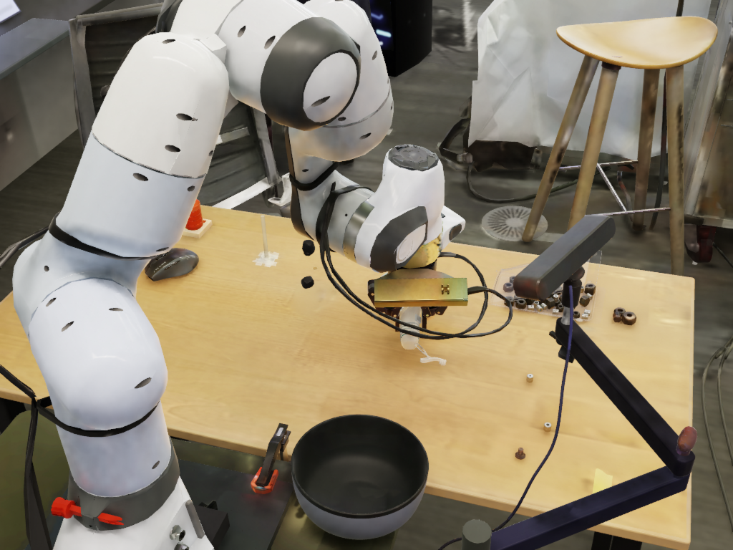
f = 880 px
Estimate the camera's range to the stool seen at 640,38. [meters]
About 2.44 m.

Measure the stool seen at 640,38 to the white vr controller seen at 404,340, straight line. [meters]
About 1.48 m.

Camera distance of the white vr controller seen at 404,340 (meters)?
About 1.39 m.

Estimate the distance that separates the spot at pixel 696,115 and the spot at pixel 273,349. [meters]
About 1.97 m.

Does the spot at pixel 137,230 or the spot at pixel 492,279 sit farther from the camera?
The spot at pixel 492,279.

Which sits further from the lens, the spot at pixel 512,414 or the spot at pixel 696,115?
The spot at pixel 696,115.

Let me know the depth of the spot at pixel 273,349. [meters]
About 1.47 m.

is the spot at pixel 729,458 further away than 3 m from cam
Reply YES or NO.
NO.

